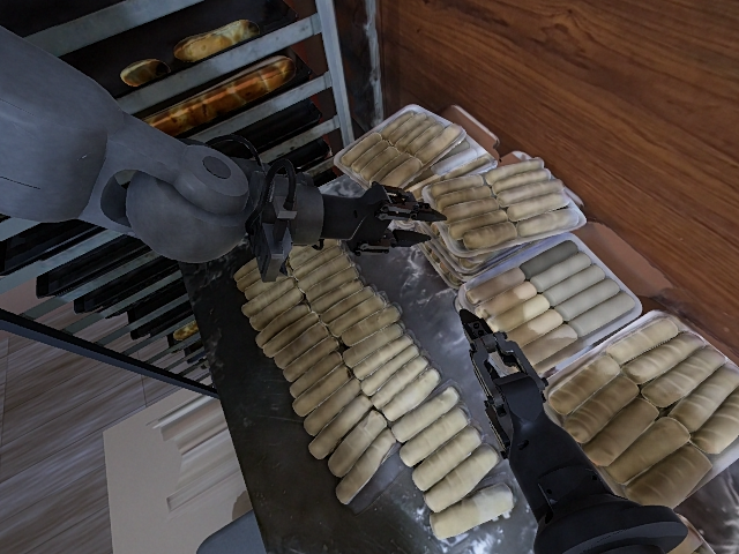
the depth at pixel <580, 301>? 15.7 inches
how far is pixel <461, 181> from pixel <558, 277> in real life 7.5 inches
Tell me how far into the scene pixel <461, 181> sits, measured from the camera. 18.6 inches
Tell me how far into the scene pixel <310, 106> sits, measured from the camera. 24.9 inches
